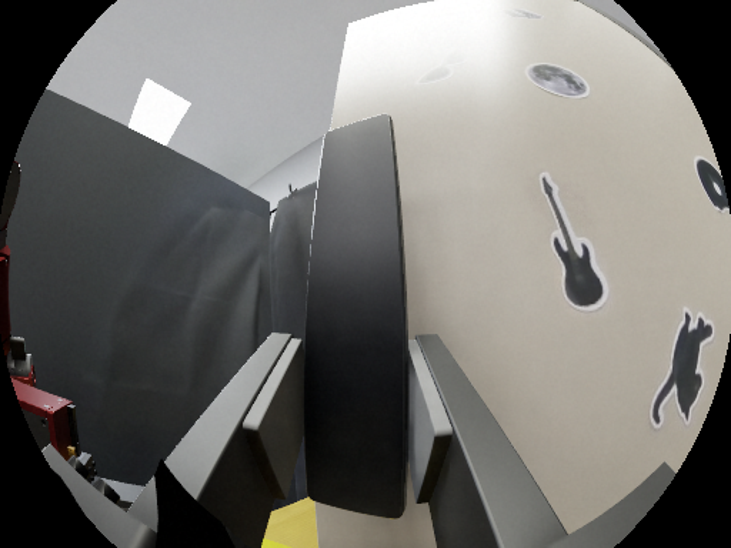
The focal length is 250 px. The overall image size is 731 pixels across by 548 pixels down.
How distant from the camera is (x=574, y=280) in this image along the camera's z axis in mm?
75

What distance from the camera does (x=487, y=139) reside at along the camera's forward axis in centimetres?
10.6

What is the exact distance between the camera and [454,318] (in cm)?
9.0

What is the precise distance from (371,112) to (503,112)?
3.23 inches

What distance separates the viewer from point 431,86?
0.434 ft

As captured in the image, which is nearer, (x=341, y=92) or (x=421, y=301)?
(x=421, y=301)

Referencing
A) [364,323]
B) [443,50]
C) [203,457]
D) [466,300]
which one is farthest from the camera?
[443,50]

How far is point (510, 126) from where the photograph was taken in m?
0.10

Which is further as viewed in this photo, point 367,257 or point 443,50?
point 443,50

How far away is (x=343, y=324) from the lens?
68mm

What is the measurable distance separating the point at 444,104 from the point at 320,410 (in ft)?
0.53

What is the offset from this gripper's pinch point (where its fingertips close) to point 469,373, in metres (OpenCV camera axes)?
(0.041, 0.004, 0.009)

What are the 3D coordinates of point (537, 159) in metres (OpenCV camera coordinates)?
(0.082, -0.054, 0.093)

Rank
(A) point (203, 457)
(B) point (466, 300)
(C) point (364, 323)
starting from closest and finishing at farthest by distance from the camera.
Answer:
(A) point (203, 457) → (C) point (364, 323) → (B) point (466, 300)

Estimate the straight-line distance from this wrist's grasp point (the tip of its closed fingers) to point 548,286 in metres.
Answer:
0.08

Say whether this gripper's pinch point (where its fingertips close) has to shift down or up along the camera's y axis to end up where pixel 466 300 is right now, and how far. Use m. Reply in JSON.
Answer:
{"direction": "up", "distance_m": 0.021}

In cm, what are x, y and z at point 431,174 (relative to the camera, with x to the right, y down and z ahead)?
(3.1, -4.7, 11.2)

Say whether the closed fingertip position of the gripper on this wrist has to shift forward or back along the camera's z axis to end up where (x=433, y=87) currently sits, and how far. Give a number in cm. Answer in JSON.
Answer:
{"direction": "forward", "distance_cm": 5.9}

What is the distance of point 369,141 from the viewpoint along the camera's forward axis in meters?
0.09

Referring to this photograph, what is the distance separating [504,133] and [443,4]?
28.2 cm

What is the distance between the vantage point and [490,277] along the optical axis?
0.292ft

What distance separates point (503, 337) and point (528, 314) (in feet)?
0.04

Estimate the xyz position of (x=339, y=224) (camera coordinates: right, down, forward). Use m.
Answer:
(-0.008, -0.016, 0.079)

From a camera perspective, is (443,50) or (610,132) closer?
(610,132)

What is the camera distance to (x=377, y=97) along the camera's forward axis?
0.480 feet

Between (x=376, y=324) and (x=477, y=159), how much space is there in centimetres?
9.4

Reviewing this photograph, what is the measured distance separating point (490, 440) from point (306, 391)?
0.170 ft
